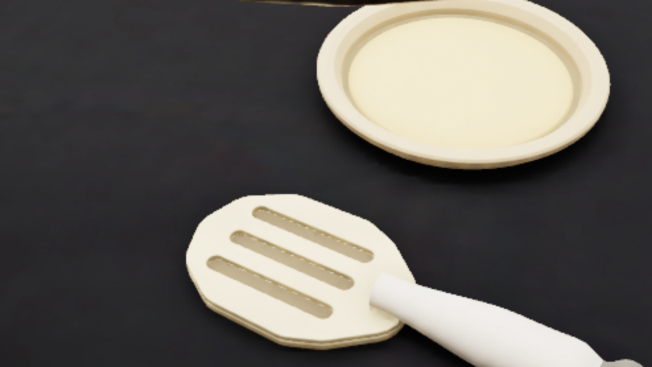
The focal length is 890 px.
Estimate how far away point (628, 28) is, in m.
0.443
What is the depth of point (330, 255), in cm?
32.9
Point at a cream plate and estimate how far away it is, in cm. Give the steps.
Location: (510, 100)
Opposite edges: (323, 96), (608, 70)
Size in pixels = √((608 - 323)² + (96 - 70)²) = 286 px
Actual size ≈ 12.7 cm
Depth = focal length · actual size / size in pixels = 890 · 12.7 / 286 = 39.5 cm
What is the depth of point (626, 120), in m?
0.392
